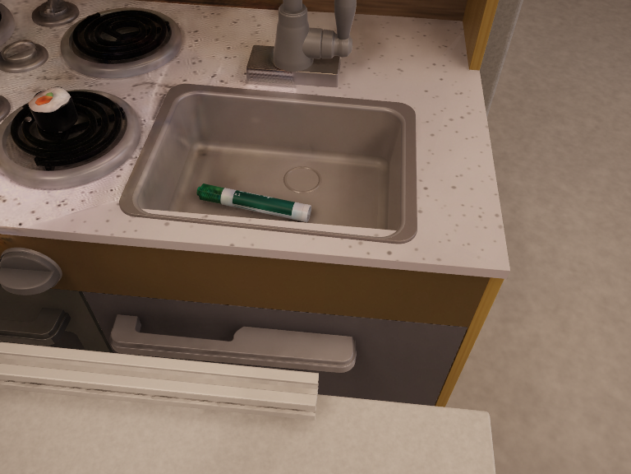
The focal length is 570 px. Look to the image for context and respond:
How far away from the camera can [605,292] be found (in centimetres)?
118.4

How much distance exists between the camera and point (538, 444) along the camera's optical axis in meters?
0.977

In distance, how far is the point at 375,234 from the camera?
0.478m

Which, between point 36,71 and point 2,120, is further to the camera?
point 36,71

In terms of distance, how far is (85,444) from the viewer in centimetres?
31.2

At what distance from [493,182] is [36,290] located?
0.421 meters

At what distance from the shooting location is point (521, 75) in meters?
1.682

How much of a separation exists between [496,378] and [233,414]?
0.839 m

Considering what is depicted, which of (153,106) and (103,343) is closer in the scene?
(153,106)

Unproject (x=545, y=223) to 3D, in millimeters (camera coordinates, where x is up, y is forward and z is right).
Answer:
(31, 1305, 525)

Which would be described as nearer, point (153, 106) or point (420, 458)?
point (420, 458)

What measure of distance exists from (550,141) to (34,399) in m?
1.441

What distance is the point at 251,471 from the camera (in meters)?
0.305

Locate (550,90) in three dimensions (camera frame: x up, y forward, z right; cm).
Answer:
(41.8, 163.4, 67.2)

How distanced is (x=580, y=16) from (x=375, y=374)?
1.768 meters

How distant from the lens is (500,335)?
1.114 meters

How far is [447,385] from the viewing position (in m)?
0.623

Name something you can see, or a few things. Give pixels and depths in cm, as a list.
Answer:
- green marker [234,195]: 57.4 cm
- stove knob [11,53]: 61.7 cm
- tap lever [343,32]: 57.7 cm
- panel knob [16,269]: 51.3 cm
